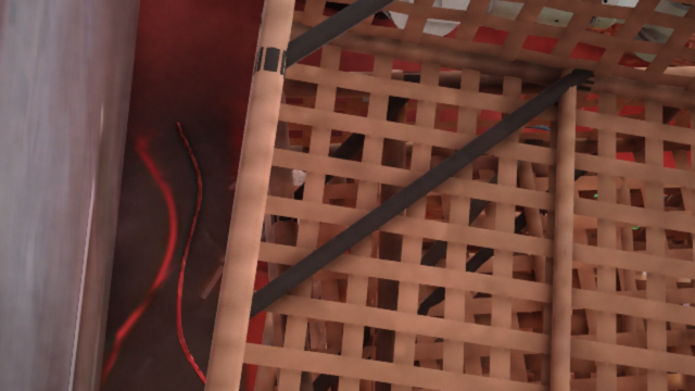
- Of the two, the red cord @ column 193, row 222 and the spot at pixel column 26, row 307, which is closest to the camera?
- The spot at pixel column 26, row 307
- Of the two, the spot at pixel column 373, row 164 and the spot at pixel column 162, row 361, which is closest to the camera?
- The spot at pixel column 373, row 164
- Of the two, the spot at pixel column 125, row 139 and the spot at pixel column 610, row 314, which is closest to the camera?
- The spot at pixel column 610, row 314
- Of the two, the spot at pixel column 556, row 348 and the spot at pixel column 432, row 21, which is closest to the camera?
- The spot at pixel column 556, row 348
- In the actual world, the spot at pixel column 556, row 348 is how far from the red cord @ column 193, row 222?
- ~123.8 centimetres
